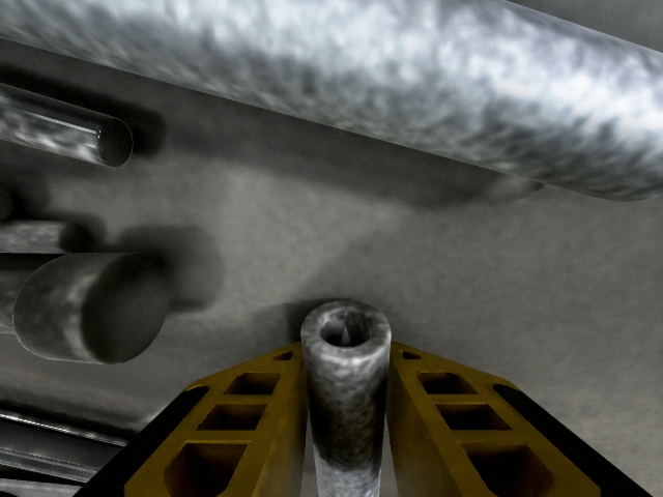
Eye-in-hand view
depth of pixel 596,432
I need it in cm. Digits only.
11.3
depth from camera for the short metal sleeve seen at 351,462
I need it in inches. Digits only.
3.1
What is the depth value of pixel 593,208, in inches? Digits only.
2.8
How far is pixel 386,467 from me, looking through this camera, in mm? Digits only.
127
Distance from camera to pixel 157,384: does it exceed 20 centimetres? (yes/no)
No.
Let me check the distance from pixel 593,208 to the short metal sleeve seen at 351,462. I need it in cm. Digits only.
9.7
